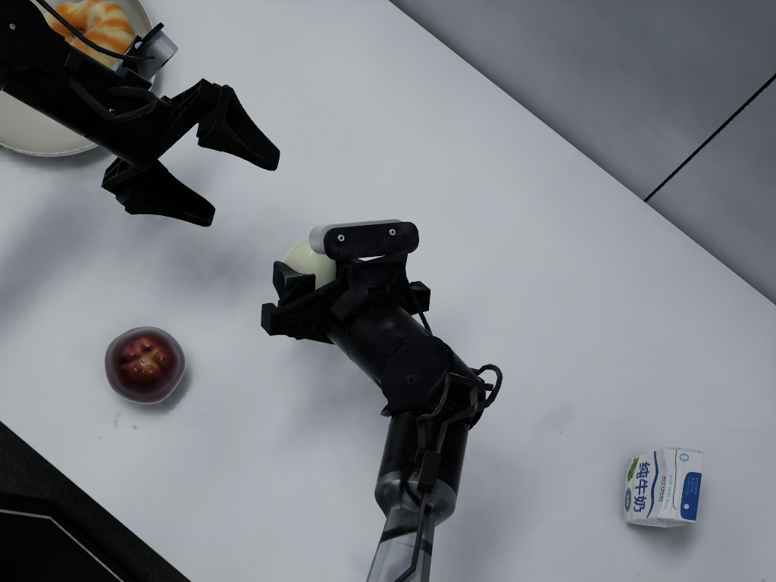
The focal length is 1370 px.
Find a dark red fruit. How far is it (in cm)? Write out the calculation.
Position in the image: (140, 352)
Endpoints: (116, 392), (172, 336)
Size in pixels = √((172 − 116)² + (392 − 336)²) = 79 px
Actual size ≈ 7.3 cm
Distance = focal length × actual size ÷ size in pixels = 1370 × 7.3 ÷ 79 = 126.6 cm
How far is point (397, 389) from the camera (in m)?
0.975
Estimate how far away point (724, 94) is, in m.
1.109
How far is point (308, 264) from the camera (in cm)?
115.0
